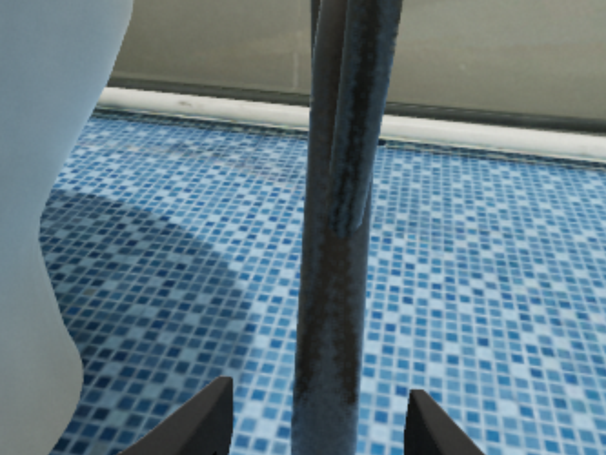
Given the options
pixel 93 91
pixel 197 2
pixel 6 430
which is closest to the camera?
pixel 93 91

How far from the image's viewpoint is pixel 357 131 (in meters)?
0.064

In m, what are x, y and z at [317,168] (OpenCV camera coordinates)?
(0.002, -0.009, 0.074)

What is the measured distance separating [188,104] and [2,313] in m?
0.508

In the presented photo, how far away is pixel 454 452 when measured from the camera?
7.8 cm

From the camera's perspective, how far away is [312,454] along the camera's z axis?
0.352 feet

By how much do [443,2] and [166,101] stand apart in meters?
0.423

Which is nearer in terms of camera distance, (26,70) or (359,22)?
(359,22)

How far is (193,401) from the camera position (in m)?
0.093

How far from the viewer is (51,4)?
0.155 metres

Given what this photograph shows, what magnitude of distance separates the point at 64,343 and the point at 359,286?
32.6 centimetres

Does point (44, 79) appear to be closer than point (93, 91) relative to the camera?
Yes

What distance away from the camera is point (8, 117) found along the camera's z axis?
0.171 meters

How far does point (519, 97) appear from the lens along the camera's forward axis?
2.608 feet

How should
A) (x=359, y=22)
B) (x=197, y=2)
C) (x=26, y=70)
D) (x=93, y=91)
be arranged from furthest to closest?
1. (x=197, y=2)
2. (x=93, y=91)
3. (x=26, y=70)
4. (x=359, y=22)

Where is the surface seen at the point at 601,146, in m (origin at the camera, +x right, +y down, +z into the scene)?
(0.376, -0.102, 0.643)

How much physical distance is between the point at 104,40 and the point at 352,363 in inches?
6.16

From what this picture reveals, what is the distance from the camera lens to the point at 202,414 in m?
0.088

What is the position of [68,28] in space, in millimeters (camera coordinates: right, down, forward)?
(-74, -63, 167)

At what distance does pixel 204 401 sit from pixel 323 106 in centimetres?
5.7

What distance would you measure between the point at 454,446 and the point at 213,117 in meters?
0.701

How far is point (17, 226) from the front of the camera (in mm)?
245

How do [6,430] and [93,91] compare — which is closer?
[93,91]
